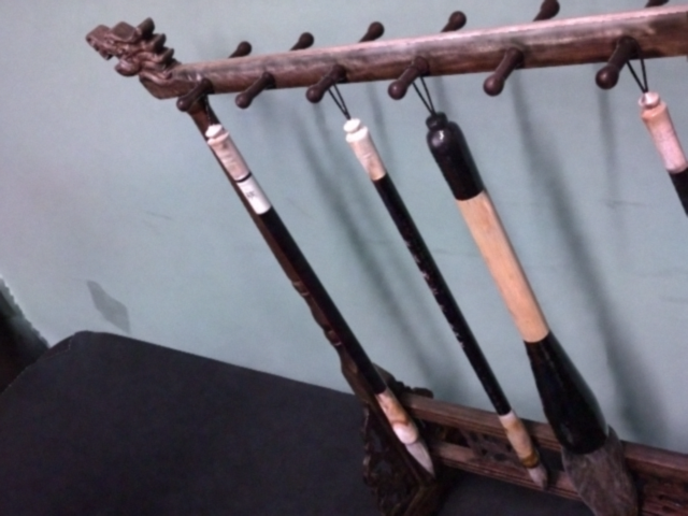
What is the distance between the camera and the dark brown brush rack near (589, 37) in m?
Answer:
0.289 meters
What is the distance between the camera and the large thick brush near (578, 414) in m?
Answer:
0.421 meters
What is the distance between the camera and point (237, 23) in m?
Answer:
0.485 meters
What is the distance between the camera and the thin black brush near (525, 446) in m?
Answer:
0.476 meters
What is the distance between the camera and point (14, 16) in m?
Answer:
0.615 meters
